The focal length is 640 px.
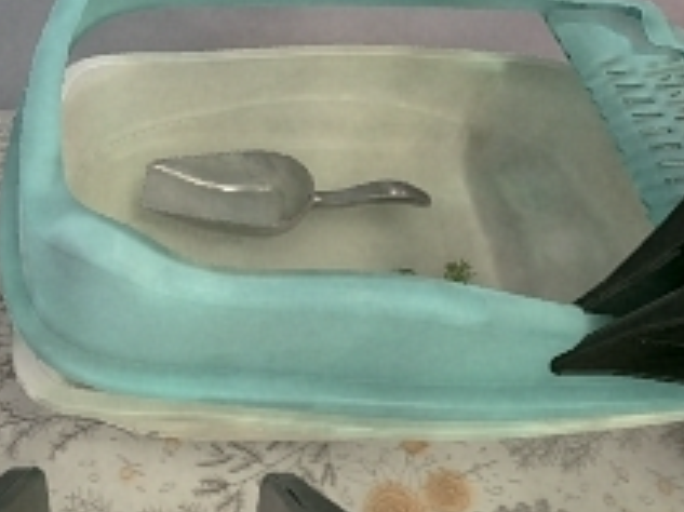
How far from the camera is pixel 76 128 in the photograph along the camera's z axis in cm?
50.5

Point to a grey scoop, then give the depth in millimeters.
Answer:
[215, 199], 557 millimeters

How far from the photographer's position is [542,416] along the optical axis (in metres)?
0.36

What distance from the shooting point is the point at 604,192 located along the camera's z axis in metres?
0.60

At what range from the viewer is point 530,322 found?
13.06 inches

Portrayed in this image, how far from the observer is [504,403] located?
35.8cm

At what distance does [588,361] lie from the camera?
0.35 m

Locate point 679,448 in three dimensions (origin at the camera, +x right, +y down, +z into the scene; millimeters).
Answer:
(219, 134, 534)

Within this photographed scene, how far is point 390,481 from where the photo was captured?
1.528 ft

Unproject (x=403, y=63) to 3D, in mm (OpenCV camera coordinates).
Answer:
(41, -165, 579)

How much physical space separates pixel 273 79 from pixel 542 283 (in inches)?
10.95

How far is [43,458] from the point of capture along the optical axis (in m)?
0.41
